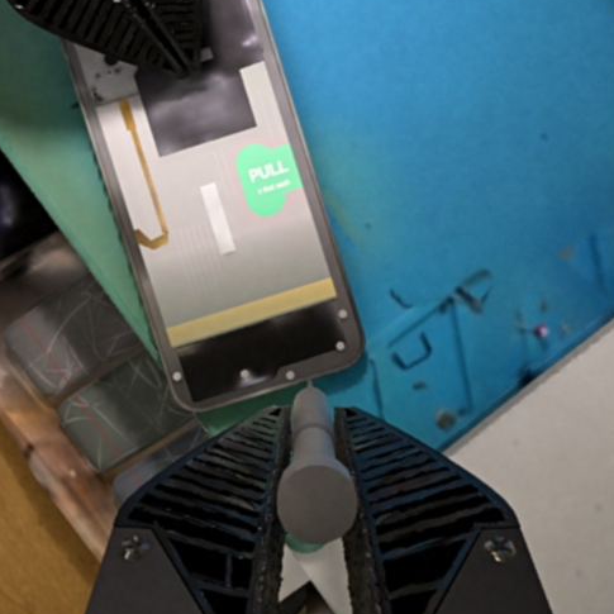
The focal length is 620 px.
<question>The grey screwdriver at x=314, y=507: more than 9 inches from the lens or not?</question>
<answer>no</answer>
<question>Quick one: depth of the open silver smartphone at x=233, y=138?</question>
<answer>8.3 inches</answer>
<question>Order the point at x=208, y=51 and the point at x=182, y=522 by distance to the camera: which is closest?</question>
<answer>the point at x=182, y=522</answer>
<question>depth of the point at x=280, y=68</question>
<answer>8.2 inches</answer>
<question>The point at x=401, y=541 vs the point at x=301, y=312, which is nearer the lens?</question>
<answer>the point at x=401, y=541</answer>
